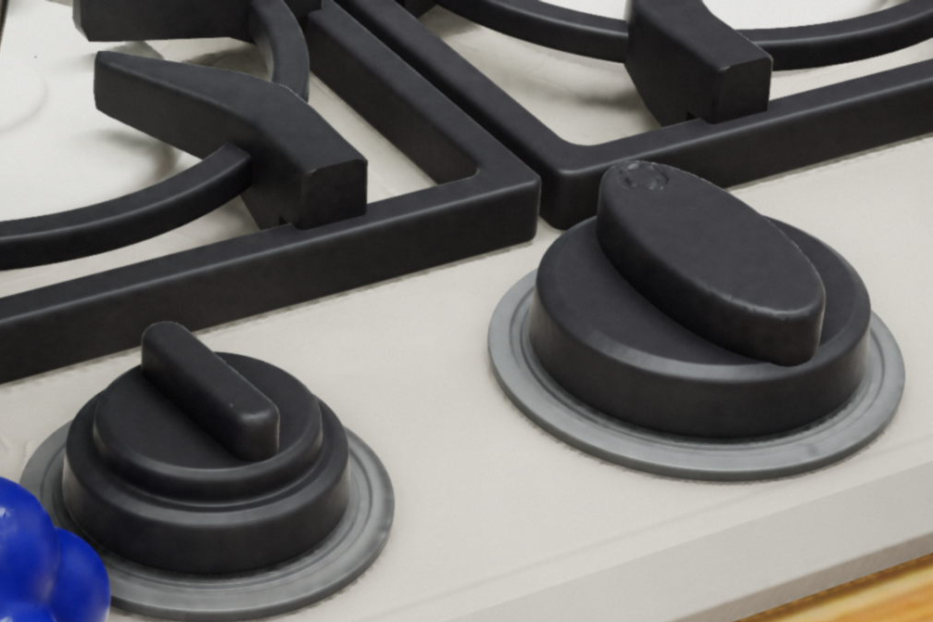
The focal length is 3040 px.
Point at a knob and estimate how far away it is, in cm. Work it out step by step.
Location: (235, 486)
Edge pixels: (97, 394), (322, 600)
Apparent span = √((322 − 97)² + (600 − 394)²) = 305 px
Physical span ≈ 4.2 cm
Depth = focal length × physical span / apparent span = 3040 × 4.2 / 305 = 41.9 cm
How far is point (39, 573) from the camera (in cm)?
38.0
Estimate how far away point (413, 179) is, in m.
0.500
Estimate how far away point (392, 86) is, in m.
0.503
